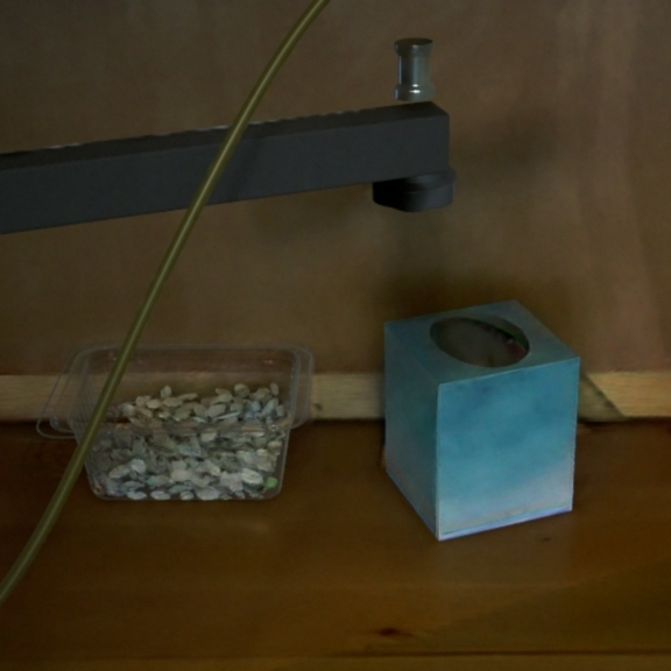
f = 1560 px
**The blue tissue box — how wide is it in reality? Use mm. Answer in JSON.**
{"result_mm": 151}

